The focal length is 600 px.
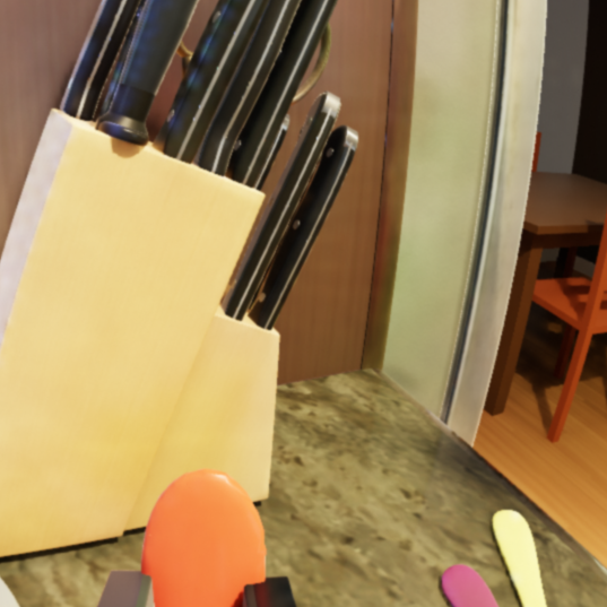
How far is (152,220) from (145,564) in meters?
0.179

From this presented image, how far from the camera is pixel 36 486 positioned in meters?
0.257

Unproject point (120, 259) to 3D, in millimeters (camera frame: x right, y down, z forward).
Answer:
(-75, -19, 237)

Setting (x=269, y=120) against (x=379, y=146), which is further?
(x=379, y=146)

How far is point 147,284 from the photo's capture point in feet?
0.811

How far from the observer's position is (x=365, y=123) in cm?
41.8

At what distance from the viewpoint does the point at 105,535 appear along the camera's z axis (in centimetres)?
28.7

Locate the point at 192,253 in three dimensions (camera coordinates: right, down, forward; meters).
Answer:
(-0.047, -0.022, 0.252)

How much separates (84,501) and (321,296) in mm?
244

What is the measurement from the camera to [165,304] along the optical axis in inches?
10.03

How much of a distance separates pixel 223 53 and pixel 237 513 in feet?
0.649

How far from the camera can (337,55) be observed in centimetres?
38.8

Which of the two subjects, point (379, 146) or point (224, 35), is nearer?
point (224, 35)

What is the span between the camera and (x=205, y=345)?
0.276 m

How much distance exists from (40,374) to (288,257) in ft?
0.413

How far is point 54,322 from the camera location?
0.233m

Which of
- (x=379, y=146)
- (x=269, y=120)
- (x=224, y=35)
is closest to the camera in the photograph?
(x=224, y=35)
